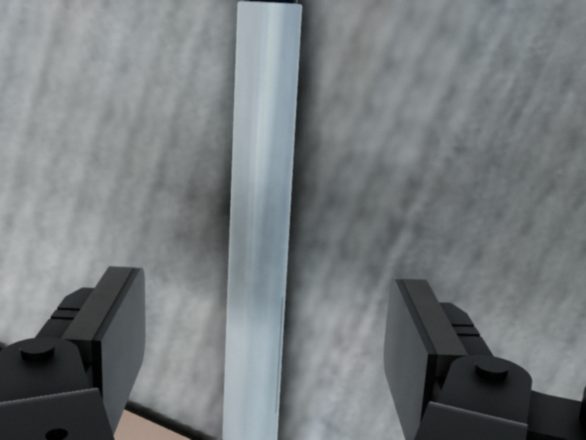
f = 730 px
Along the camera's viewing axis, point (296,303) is 18 cm out.
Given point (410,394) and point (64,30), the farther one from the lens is point (64,30).
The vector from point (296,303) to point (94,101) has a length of 7 cm.
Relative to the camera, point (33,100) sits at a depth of 17 cm.
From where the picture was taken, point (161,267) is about 18 cm away.
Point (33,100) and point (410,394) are 11 cm apart.
